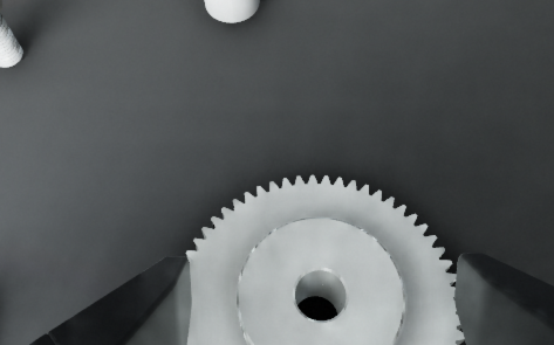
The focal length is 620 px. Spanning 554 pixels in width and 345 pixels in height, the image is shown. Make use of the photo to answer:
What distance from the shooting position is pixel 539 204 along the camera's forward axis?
154 millimetres

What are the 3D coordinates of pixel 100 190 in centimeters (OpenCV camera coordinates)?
(-4.4, 0.4, 15.6)

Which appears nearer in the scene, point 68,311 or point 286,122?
point 68,311

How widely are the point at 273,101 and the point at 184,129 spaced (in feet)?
0.082

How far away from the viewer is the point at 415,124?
0.537ft

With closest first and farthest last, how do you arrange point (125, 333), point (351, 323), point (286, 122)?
point (125, 333) < point (351, 323) < point (286, 122)

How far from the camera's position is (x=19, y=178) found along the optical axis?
0.158 meters

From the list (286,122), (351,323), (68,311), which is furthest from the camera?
(286,122)

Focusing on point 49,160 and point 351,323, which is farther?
point 49,160

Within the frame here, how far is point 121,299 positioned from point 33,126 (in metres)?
0.092

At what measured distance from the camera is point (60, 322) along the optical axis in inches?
5.59

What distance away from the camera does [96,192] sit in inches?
6.14

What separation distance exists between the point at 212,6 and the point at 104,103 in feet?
0.133

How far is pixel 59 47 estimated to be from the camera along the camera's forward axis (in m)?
0.176

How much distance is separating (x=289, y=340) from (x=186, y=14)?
0.339 feet

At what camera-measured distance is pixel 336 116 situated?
165mm

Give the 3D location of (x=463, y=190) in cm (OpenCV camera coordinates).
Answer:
(4.6, 0.4, 15.5)

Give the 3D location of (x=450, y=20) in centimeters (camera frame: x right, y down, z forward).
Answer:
(5.0, -4.4, 17.9)

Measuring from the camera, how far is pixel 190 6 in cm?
18.2

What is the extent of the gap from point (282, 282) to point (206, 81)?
68mm

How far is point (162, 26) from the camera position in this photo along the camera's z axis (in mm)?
179

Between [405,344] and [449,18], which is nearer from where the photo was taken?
[405,344]

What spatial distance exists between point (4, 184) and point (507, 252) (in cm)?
12.5
